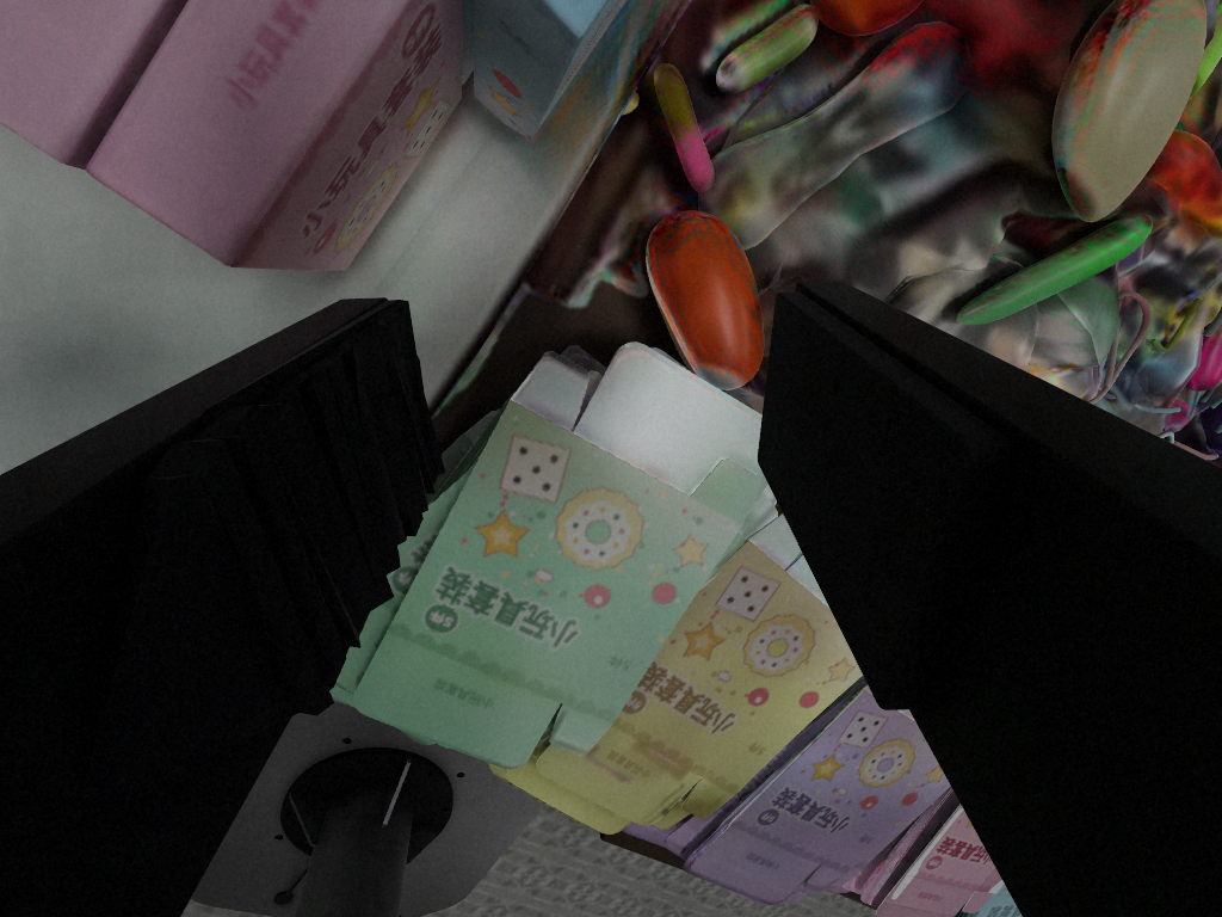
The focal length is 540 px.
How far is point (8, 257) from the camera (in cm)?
15.6
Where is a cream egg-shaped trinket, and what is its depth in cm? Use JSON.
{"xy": [1131, 99], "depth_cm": 12.6}
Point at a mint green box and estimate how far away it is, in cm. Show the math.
Position in the image: (524, 639)
Opposite edges: (453, 749), (680, 373)
Size in the image = √((680 − 453)² + (749 − 373)²) = 439 px
Actual size ≈ 14.8 cm
Distance from the camera = focal length × actual size ÷ size in the image = 540 × 14.8 ÷ 439 = 18.2 cm
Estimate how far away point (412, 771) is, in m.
0.827
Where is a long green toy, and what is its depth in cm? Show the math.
Position in the image: (1047, 277)
Opposite edges: (962, 323), (1152, 222)
Size in the image = √((1152 − 962)² + (323 − 222)²) = 215 px
Actual size ≈ 6.0 cm
Distance from the camera = focal length × actual size ÷ size in the image = 540 × 6.0 ÷ 215 = 15.1 cm
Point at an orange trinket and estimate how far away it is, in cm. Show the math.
Position in the image: (727, 320)
Opposite edges: (679, 211), (738, 387)
Size in the image = √((738 − 679)² + (387 − 211)²) = 186 px
Actual size ≈ 5.6 cm
Distance from the camera = focal length × actual size ÷ size in the image = 540 × 5.6 ÷ 186 = 16.3 cm
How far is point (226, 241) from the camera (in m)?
0.087
